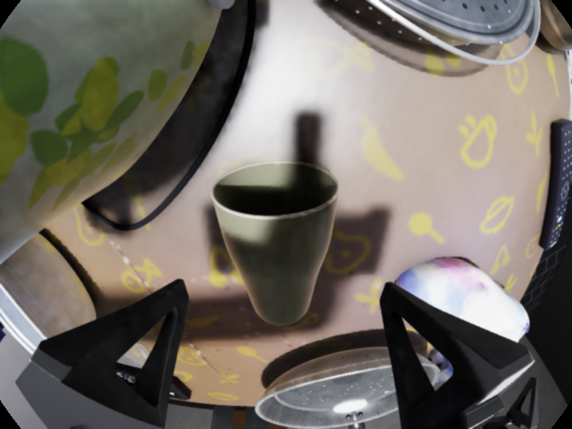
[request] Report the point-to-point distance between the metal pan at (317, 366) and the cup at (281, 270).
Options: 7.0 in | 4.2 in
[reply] 7.0 in
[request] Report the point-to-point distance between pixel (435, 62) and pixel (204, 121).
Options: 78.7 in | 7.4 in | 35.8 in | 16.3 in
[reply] 7.4 in
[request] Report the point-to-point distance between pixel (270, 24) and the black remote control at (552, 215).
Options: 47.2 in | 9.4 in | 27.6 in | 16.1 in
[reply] 16.1 in
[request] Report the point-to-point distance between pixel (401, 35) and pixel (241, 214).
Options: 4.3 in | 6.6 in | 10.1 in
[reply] 6.6 in
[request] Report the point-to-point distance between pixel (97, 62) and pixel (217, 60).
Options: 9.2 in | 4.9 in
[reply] 4.9 in
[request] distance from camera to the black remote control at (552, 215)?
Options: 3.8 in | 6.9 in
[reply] 6.9 in
